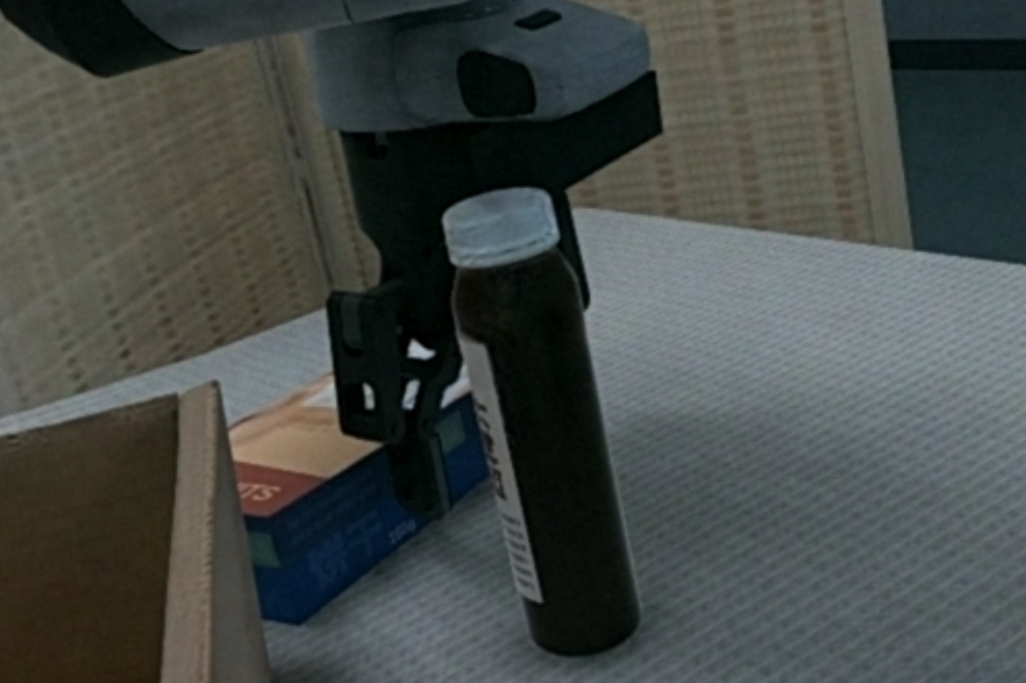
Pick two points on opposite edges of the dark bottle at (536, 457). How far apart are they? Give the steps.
Actual span ~ 4.1 cm
Edge pixels: (489, 467), (608, 444)
Span in pixels = sqrt((608 - 489)**2 + (467 - 444)**2) = 121 px
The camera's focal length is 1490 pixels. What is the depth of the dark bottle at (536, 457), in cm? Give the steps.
Depth = focal length * actual span / span in pixels = 1490 * 4.1 / 121 = 50.5 cm
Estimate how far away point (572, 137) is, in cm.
53.3
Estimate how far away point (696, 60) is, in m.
1.183
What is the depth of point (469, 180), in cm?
56.5
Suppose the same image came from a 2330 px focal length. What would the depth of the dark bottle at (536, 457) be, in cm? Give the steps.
Depth = focal length * actual span / span in pixels = 2330 * 4.1 / 121 = 79.0 cm
